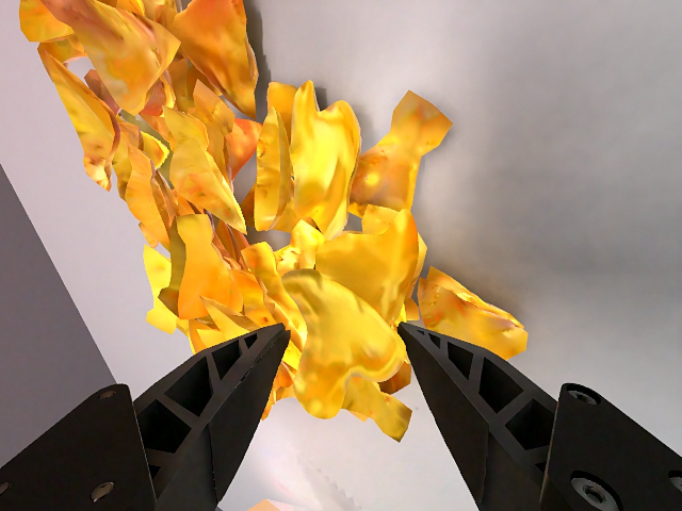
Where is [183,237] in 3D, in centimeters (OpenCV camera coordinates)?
(-9.8, -1.1, 16.0)

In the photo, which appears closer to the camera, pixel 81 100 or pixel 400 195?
pixel 400 195

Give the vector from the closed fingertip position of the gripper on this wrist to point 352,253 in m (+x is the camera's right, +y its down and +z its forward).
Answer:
(0.005, -0.037, 0.021)

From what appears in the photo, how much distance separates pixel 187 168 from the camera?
165 millimetres

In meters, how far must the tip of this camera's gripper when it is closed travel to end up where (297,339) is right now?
0.032

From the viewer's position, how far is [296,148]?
0.146 m

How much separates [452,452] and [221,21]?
0.199 m

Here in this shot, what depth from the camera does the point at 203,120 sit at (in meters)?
0.152

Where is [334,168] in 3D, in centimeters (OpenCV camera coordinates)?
(-0.4, -4.8, 14.1)

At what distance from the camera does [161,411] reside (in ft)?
0.210

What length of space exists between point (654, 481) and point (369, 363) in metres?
0.085

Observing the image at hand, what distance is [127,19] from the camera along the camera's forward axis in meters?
0.125

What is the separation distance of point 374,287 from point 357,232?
41 mm

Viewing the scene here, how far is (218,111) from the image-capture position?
142mm

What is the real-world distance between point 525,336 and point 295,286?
11.2 centimetres

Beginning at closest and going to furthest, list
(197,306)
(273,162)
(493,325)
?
(493,325), (273,162), (197,306)

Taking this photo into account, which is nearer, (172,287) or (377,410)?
(377,410)

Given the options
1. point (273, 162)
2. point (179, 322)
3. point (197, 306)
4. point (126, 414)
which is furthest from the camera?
point (179, 322)

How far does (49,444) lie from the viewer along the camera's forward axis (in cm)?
4.5

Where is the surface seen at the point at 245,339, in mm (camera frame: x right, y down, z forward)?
(-37, 33, 100)

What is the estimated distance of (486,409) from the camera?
6.1cm

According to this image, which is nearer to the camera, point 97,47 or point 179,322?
point 97,47

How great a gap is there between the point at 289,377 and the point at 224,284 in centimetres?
9.8

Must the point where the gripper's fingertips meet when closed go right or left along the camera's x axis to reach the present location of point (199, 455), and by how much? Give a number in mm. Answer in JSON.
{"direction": "left", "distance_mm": 31}

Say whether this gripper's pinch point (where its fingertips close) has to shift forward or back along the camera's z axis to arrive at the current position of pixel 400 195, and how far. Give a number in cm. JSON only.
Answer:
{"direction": "forward", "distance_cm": 1.9}

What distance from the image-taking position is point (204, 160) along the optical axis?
0.157m
